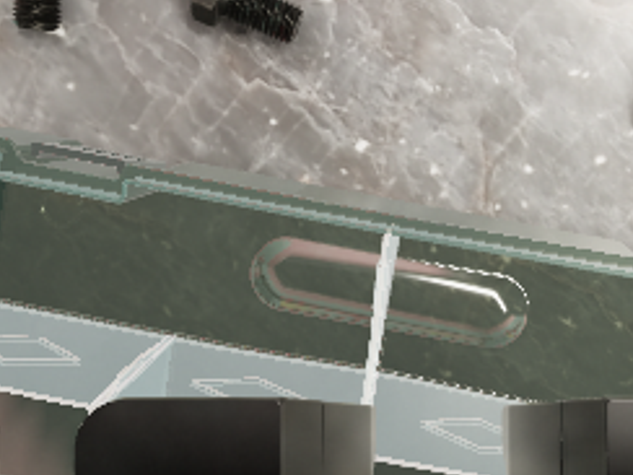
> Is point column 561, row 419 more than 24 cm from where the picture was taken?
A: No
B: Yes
A
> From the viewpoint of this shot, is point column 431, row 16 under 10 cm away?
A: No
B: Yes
A
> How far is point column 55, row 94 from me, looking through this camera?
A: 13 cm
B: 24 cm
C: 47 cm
B
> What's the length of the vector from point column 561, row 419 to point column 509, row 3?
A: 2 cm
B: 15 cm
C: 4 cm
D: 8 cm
B
